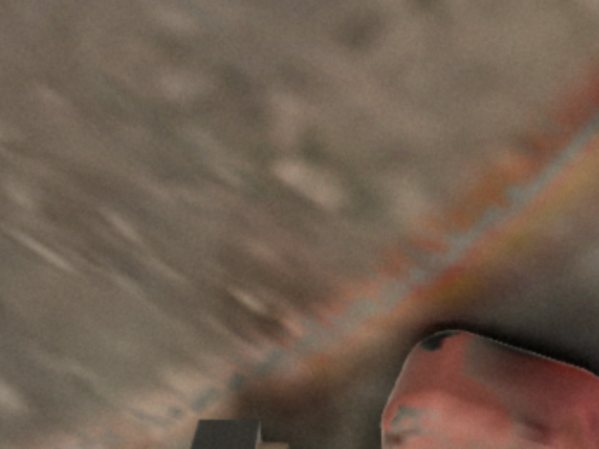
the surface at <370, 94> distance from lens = 13.2 cm
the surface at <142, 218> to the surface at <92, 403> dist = 1.7 cm
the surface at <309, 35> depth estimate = 13.0 cm
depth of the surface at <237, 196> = 13.8 cm
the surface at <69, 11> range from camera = 13.1 cm
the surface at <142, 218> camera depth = 14.0 cm
